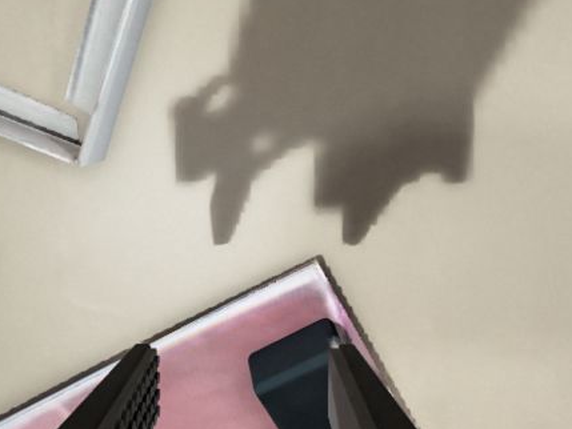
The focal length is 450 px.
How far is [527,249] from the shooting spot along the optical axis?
21.0cm

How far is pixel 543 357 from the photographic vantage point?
22.8 cm

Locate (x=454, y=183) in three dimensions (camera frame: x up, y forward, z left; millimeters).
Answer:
(14, 198, -73)

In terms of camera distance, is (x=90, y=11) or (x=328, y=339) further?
(x=328, y=339)

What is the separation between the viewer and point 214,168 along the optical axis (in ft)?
0.62

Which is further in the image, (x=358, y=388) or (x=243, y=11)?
(x=243, y=11)

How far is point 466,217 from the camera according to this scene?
0.20 m

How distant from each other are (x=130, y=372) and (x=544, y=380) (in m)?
0.21

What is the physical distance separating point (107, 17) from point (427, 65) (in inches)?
5.04

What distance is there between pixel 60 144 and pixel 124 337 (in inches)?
3.77

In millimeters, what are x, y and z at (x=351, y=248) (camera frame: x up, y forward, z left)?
(-15, 205, -29)

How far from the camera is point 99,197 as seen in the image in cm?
19.1

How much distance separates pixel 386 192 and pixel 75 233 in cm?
13.9

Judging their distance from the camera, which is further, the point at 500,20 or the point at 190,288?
the point at 190,288

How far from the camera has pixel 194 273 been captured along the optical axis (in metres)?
0.20

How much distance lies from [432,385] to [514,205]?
0.320ft

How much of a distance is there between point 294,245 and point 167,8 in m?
0.11

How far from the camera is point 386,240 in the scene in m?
0.20

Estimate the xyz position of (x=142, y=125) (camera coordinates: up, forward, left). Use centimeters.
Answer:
(3.7, 18.3, 6.0)

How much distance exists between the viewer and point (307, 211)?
0.20 meters

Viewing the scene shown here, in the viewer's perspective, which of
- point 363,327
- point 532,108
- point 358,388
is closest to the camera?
point 358,388

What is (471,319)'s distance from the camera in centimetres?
21.9

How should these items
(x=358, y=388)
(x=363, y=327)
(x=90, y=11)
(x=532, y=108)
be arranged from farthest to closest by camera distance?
1. (x=363, y=327)
2. (x=532, y=108)
3. (x=90, y=11)
4. (x=358, y=388)
